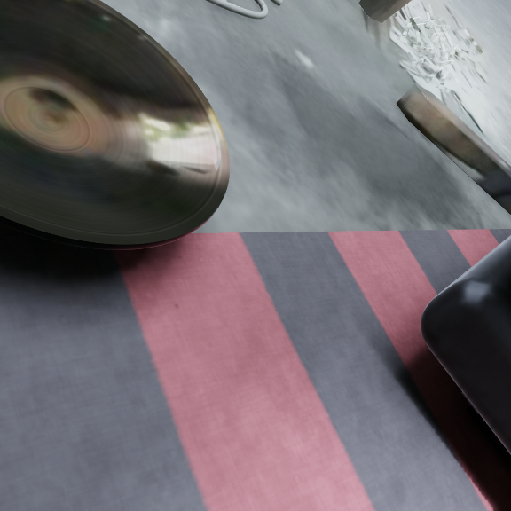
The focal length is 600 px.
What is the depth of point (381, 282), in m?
0.526
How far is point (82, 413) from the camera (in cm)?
29.1
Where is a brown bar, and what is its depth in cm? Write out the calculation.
Location: (420, 113)
Edge pixels: (459, 167), (483, 141)
Size in pixels = √((483 - 459)² + (167 - 141)²) = 35 px
Actual size ≈ 5.1 cm
Depth = focal length · actual size / size in pixels = 600 · 5.1 / 35 = 87.4 cm
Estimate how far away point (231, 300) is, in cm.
40.0
